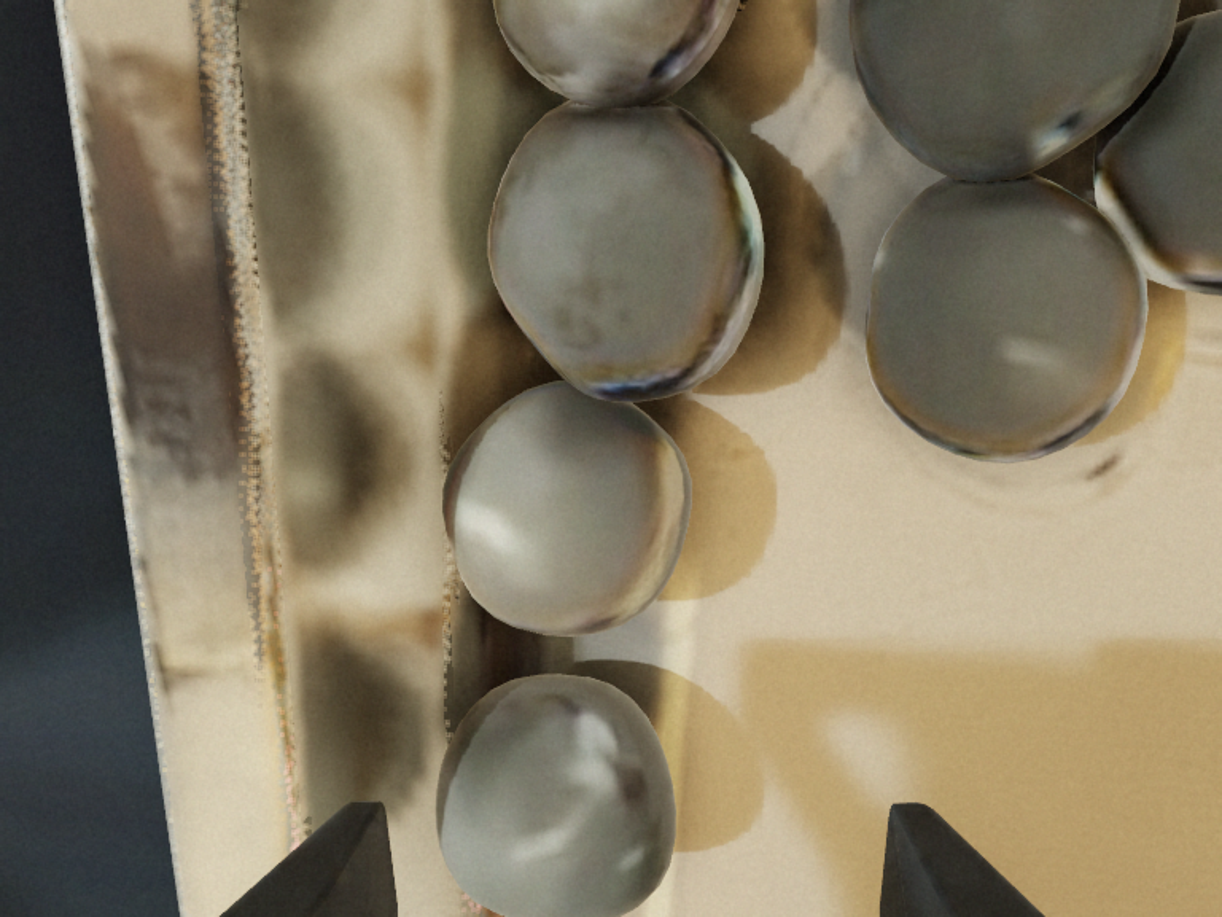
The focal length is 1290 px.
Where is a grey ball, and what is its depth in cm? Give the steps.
Pixel: (554, 822)
Opposite edges: (435, 795), (674, 795)
Size in pixels = 674 − 435 = 239 px
Physical size ≈ 2.9 cm
Distance from the camera = focal length × physical size / size in pixels = 1290 × 2.9 / 239 = 15.7 cm
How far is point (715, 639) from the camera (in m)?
0.169
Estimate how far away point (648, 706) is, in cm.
17.4
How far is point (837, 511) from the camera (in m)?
0.160
